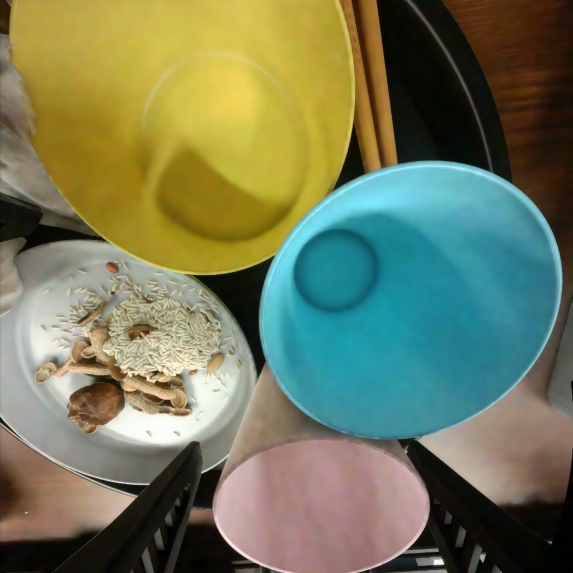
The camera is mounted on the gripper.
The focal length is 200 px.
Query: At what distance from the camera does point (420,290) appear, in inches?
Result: Around 3.7 inches.
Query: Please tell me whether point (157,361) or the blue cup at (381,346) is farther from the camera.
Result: Point (157,361).
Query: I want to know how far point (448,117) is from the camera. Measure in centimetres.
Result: Around 10.1 centimetres.
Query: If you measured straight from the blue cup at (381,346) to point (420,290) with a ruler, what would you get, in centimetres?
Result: Around 3.2 centimetres.
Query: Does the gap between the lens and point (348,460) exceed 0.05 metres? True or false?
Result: True.
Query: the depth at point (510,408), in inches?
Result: Around 6.4 inches.
